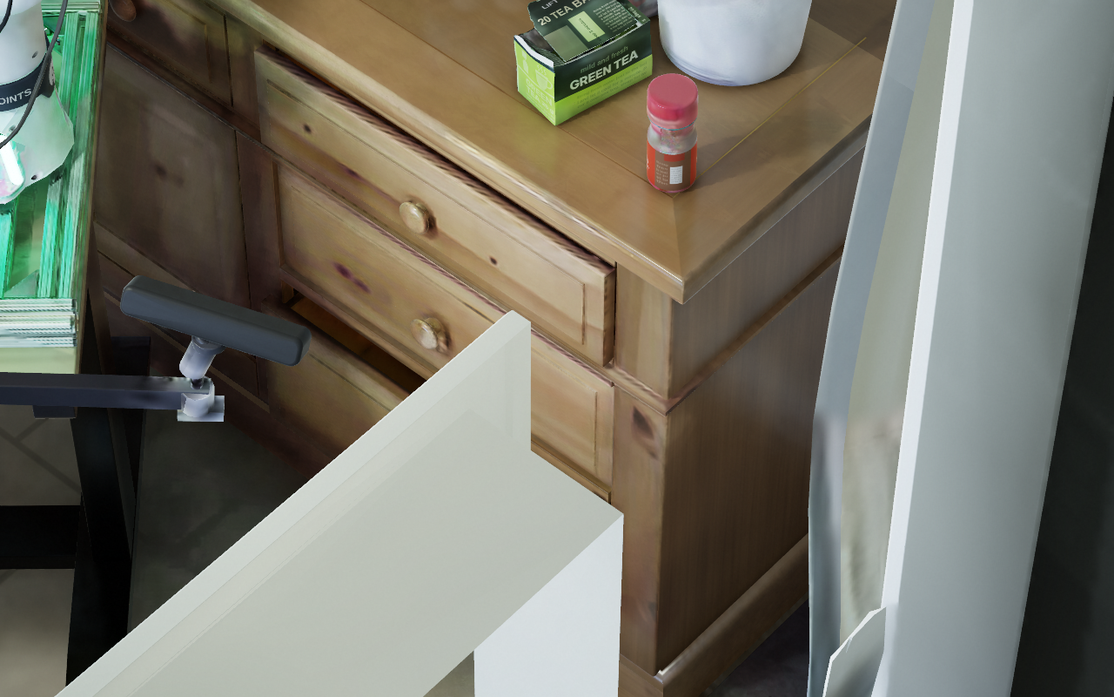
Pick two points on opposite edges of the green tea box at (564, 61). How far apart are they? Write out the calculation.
Actual size ≈ 15.2 cm
Endpoints: (517, 65), (651, 55)
Size in pixels = √((651 - 517)² + (65 - 55)²) = 134 px
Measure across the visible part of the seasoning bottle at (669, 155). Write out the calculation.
Actual size ≈ 5.3 cm
Endpoints: (646, 155), (697, 155)
Size in pixels = 697 - 646 = 51 px
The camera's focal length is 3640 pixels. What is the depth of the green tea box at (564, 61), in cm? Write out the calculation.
Distance = focal length × actual size / size in pixels = 3640 × 15.2 / 134 = 412.9 cm
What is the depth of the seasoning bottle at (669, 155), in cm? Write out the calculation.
Distance = focal length × actual size / size in pixels = 3640 × 5.3 / 51 = 378.3 cm
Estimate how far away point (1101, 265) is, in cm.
256.1
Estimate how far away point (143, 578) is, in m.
4.674
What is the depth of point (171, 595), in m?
4.656
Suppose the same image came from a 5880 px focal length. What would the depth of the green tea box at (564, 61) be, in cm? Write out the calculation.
Distance = focal length × actual size / size in pixels = 5880 × 15.2 / 134 = 667.0 cm
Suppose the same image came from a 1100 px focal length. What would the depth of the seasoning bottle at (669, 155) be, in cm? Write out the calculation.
Distance = focal length × actual size / size in pixels = 1100 × 5.3 / 51 = 114.3 cm
